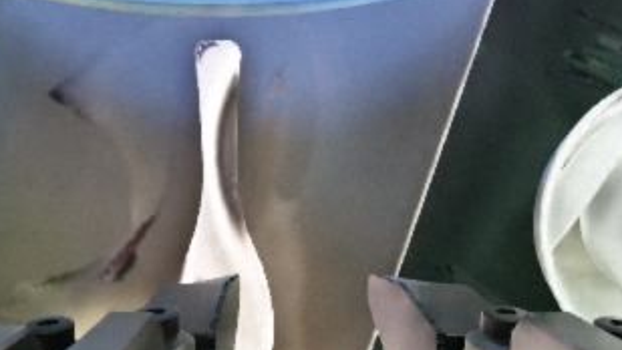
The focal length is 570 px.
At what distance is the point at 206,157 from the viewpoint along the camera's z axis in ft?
0.658

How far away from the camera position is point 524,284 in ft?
0.860

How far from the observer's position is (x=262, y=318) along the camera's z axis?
0.205 meters

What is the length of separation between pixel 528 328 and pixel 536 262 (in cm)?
21.3

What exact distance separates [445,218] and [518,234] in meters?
0.033

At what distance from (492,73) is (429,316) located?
0.195m

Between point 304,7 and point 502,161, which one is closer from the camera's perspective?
point 304,7

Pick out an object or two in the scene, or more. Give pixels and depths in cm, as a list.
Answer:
- spoon (616, 137): 21.2 cm

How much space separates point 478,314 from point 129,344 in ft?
0.188

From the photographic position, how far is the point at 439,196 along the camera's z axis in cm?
26.0

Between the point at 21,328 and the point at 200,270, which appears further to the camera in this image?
the point at 200,270

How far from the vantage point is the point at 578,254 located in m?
0.253

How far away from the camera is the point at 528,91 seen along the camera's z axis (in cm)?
26.3

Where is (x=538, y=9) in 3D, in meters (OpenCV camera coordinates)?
(0.101, -0.074, 0.264)

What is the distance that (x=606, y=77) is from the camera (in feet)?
0.871

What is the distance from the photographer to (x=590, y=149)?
8.56 inches

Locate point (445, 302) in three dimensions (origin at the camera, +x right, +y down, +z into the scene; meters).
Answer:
(0.022, 0.021, 0.097)

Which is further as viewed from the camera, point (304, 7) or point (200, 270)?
point (200, 270)
